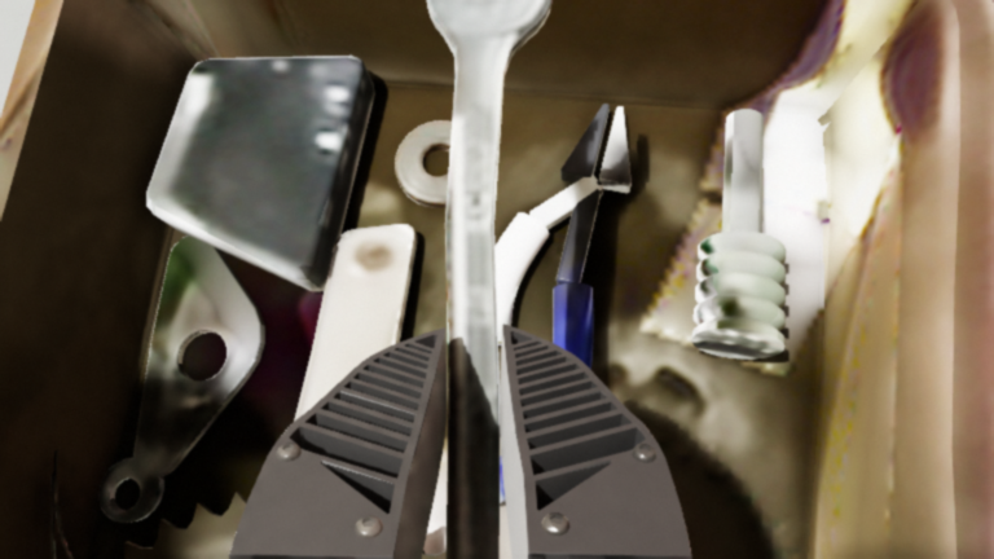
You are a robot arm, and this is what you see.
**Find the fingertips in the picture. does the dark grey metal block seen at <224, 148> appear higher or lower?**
higher

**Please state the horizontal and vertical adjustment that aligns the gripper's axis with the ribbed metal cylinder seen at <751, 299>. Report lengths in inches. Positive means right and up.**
3.5, -0.7

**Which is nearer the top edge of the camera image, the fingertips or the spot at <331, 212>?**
the spot at <331, 212>

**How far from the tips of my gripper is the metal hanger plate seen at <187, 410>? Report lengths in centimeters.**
15.9

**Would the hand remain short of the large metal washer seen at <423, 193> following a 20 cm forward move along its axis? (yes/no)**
no

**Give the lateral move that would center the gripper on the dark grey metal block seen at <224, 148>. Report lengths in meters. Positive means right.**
-0.102

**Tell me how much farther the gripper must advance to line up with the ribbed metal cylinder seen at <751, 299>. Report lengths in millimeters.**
70

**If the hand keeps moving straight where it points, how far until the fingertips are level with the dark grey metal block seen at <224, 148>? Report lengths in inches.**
5.4

